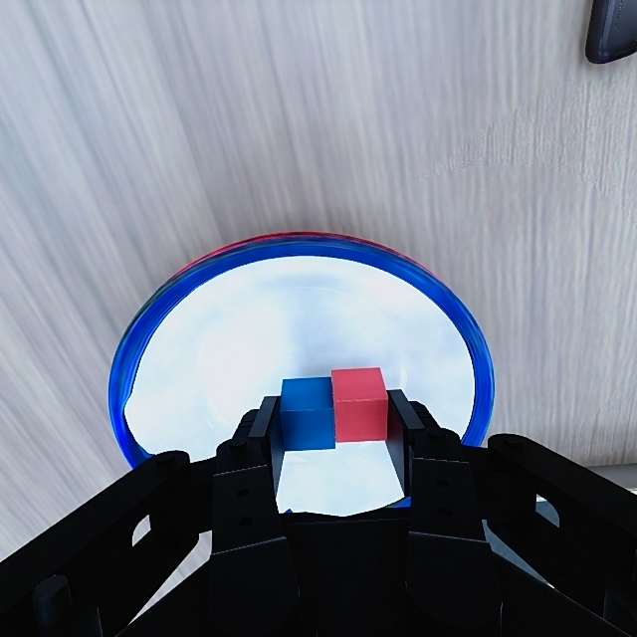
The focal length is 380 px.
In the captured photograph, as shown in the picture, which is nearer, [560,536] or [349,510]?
[560,536]

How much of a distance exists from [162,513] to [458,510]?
0.237 feet

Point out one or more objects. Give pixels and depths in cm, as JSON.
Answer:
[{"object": "red block", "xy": [358, 414], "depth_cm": 14.1}, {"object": "blue block", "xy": [304, 409], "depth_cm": 14.1}]

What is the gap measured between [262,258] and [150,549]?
0.084 metres

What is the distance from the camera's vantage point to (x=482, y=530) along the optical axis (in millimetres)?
64

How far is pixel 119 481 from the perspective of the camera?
9.4 centimetres

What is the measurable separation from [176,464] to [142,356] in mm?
51

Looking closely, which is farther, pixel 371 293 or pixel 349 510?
pixel 349 510

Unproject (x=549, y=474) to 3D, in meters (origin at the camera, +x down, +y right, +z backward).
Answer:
(0.035, 0.052, -0.087)

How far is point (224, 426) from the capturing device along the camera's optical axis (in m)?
0.182

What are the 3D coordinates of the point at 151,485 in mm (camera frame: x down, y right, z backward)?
(40, -40, -91)

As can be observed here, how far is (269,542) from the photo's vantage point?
61 mm

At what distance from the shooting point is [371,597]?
0.059m

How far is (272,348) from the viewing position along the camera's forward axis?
168 mm

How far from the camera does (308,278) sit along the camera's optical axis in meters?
0.148

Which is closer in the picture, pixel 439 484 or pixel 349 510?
pixel 439 484

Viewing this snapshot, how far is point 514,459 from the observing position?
0.093 meters

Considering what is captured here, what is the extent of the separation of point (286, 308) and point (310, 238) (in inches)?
1.93
